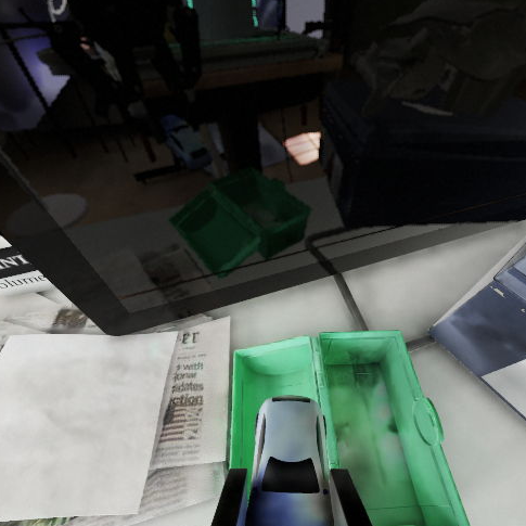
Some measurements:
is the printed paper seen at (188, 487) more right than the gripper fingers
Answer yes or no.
no
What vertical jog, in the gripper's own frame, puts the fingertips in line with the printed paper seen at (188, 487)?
down: 63 millimetres
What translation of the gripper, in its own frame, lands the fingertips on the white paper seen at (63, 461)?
left: 162 millimetres, down: 37 millimetres, forward: 97 millimetres
